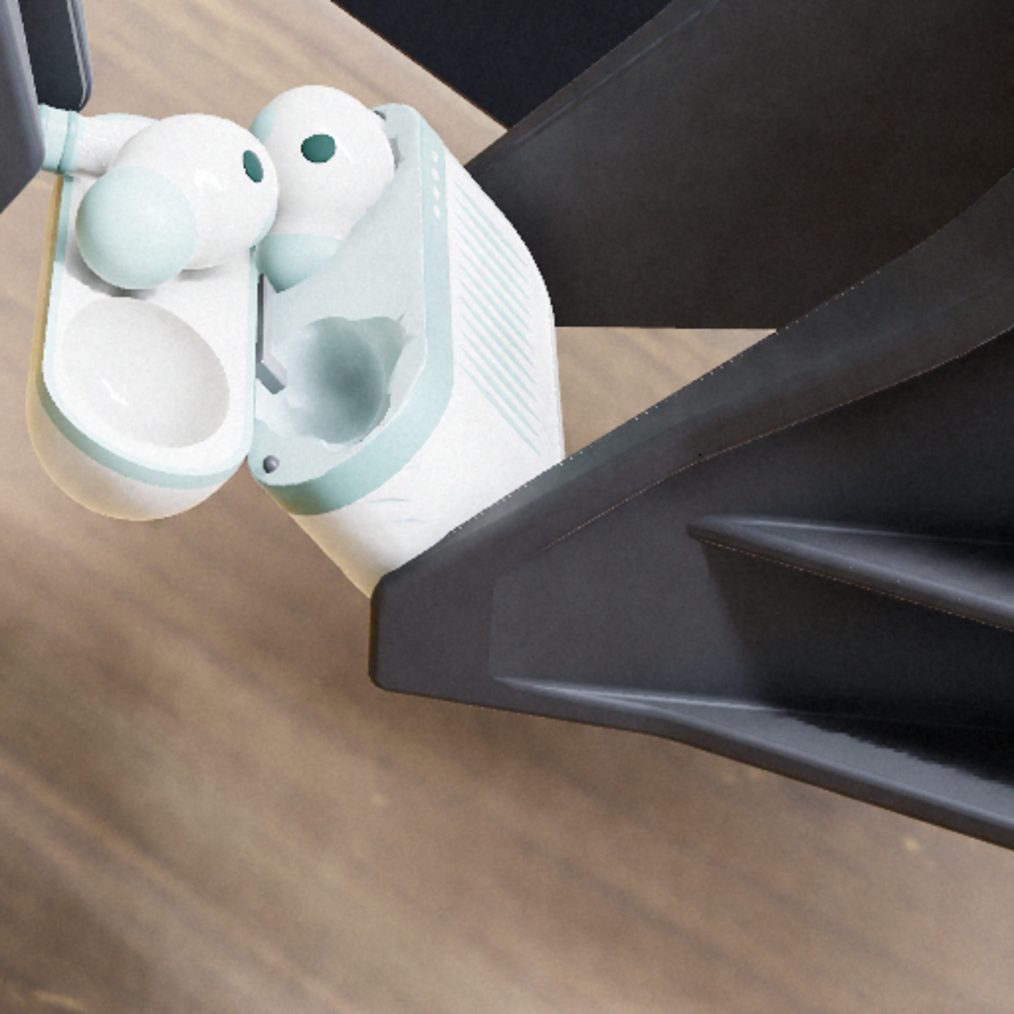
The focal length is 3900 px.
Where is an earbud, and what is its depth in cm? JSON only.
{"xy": [189, 199], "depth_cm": 37.7}
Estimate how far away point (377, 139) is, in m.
0.39
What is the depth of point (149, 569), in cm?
48.6
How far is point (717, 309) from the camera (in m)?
0.42
